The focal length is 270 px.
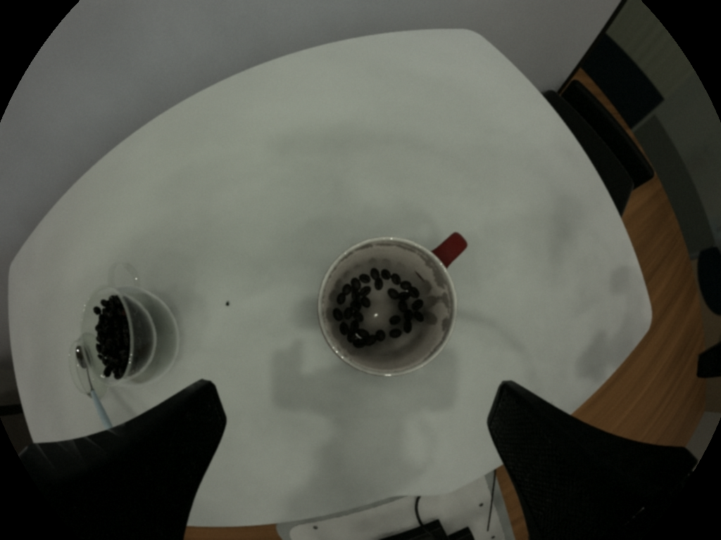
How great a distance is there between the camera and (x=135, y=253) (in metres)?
0.242

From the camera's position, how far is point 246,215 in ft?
0.819

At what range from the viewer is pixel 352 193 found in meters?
0.254

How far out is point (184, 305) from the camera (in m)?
0.231

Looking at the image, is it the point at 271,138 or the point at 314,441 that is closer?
the point at 314,441

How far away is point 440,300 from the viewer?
0.603 ft

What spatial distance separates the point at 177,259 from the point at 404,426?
281mm

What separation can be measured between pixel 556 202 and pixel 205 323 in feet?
1.343

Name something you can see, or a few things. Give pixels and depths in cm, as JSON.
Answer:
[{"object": "spoon", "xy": [78, 352], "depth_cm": 20.6}, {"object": "clear coffee cup", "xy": [145, 325], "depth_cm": 16.7}, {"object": "coffee beans", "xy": [340, 297], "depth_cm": 21.9}]

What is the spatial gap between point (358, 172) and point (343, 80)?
15.3 centimetres

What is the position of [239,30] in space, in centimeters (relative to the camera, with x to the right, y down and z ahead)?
(-18.0, -35.5, 25.5)

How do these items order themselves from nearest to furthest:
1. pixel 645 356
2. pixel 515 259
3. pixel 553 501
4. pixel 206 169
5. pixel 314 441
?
1. pixel 553 501
2. pixel 314 441
3. pixel 515 259
4. pixel 206 169
5. pixel 645 356

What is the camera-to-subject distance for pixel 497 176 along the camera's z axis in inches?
10.24

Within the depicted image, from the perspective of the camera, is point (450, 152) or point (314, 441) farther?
point (450, 152)

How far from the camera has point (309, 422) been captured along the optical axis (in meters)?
0.211

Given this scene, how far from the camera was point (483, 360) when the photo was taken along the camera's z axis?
22.2 cm

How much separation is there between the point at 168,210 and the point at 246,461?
0.286 metres

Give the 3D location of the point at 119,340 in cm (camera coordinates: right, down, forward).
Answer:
(-20.7, 6.1, 15.9)
